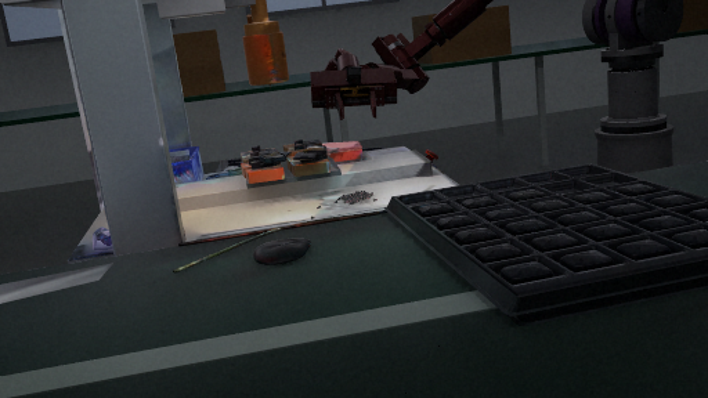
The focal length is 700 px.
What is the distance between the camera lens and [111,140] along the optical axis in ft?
3.066

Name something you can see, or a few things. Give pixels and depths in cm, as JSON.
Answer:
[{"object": "red-orange block", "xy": [346, 155], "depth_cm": 128.4}]

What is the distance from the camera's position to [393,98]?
1.317 m

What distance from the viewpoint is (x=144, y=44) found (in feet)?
2.988

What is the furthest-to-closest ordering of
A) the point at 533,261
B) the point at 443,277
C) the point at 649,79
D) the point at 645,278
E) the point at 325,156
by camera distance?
the point at 649,79 > the point at 325,156 > the point at 443,277 > the point at 533,261 > the point at 645,278

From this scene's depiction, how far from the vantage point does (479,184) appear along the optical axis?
3.343 feet

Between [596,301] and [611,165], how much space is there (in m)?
0.959

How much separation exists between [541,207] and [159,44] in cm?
86.5

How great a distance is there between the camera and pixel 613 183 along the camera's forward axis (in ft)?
3.201

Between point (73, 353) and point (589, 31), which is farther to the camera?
point (589, 31)

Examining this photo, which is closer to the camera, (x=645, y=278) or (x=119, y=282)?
(x=645, y=278)

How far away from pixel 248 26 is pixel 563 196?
597 mm

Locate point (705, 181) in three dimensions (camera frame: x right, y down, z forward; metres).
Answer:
(0.497, -0.024, 0.987)

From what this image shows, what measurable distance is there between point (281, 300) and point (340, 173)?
0.474m

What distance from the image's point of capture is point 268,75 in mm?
1182

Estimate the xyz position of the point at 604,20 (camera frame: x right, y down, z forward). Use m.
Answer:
(0.522, -0.372, 1.454)

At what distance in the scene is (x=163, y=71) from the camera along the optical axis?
4.573 feet

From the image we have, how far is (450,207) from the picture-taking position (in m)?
0.909
